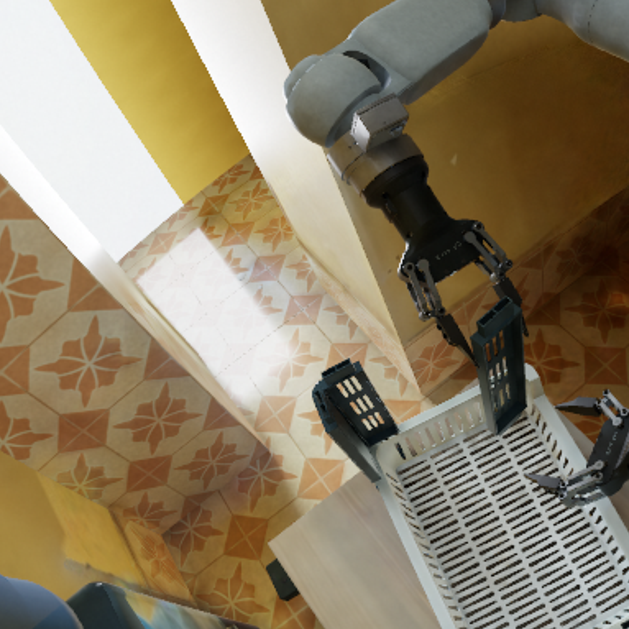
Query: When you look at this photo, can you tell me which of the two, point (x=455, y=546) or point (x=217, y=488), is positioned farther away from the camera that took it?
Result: point (x=217, y=488)
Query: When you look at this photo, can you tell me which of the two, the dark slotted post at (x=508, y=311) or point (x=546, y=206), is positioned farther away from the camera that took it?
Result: point (x=546, y=206)
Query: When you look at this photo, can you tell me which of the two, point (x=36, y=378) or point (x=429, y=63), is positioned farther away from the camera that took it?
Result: point (x=36, y=378)
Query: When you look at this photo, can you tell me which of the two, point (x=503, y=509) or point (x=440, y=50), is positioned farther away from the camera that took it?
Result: point (x=503, y=509)
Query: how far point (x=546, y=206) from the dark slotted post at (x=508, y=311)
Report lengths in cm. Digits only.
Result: 115.0
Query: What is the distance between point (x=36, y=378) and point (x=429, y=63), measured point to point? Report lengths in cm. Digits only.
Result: 108.2
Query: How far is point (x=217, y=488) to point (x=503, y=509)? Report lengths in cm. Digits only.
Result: 124.9
